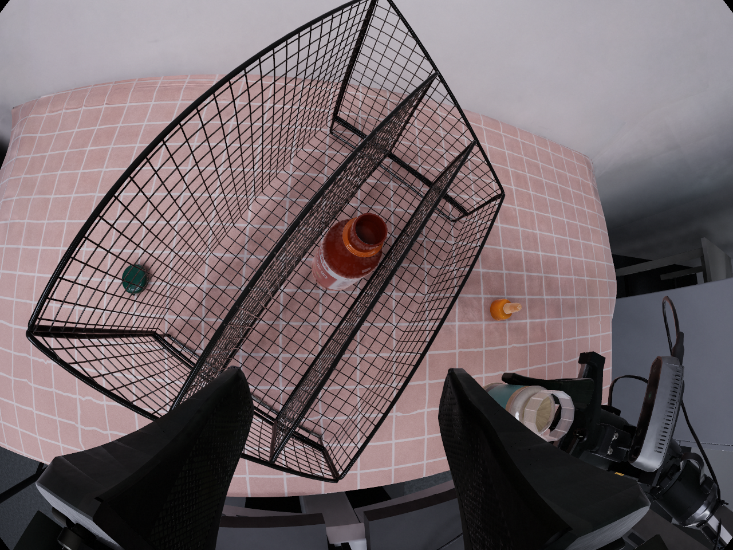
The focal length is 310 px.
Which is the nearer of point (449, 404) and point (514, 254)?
point (449, 404)

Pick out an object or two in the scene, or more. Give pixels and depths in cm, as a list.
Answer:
- reddish-brown bottle [364,240]: 22.1 cm
- black wire rack [34,327]: 9.0 cm

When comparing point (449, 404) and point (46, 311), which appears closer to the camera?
point (449, 404)

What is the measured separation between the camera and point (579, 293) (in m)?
0.509

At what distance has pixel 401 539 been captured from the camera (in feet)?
1.002

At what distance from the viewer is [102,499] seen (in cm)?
2.8

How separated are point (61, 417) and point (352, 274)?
443 mm

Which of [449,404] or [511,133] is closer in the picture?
[449,404]

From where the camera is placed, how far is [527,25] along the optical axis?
29.2cm

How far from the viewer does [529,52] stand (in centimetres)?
34.3

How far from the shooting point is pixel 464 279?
293 millimetres

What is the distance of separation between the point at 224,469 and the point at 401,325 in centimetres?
33.3

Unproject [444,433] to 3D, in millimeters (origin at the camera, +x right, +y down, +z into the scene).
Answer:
(25, 51, 88)

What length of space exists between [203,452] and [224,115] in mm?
450

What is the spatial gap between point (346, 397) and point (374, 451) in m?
0.085

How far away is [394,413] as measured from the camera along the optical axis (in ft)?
1.222

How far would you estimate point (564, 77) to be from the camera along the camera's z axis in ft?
1.234

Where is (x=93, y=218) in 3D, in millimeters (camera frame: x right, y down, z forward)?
(-132, -27, 107)
